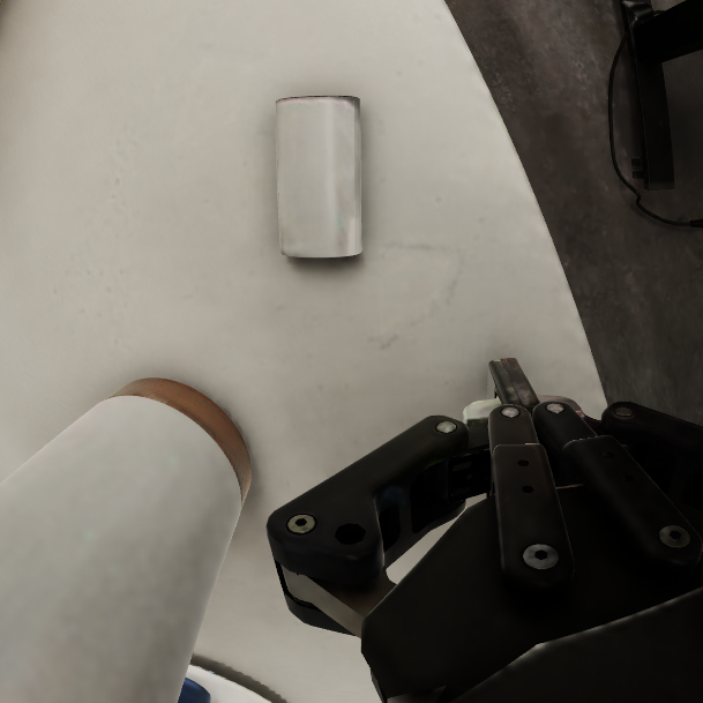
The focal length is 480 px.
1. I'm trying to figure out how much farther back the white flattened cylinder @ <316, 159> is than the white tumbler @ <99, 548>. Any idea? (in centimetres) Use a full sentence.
The difference in camera distance, the white flattened cylinder @ <316, 159> minus the white tumbler @ <99, 548>, is 4 centimetres.
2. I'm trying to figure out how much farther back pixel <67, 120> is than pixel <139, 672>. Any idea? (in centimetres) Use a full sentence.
The difference in camera distance, pixel <67, 120> minus pixel <139, 672>, is 7 centimetres.
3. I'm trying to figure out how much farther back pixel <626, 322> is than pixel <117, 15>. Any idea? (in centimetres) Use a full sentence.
The difference in camera distance, pixel <626, 322> minus pixel <117, 15>, is 88 centimetres.
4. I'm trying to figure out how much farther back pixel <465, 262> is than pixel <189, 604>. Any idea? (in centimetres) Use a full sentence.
The difference in camera distance, pixel <465, 262> minus pixel <189, 604>, is 4 centimetres.
